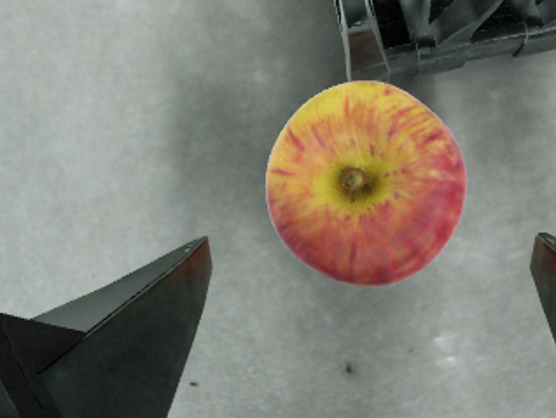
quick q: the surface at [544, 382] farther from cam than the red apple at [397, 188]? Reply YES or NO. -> YES
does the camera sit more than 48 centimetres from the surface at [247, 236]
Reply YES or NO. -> NO
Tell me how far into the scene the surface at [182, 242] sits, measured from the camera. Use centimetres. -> approx. 22.6 centimetres
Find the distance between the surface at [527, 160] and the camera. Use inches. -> approx. 7.9 inches
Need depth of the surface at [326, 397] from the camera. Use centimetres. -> approx. 21.3 centimetres
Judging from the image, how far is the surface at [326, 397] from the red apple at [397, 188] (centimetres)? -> approx. 11.2 centimetres
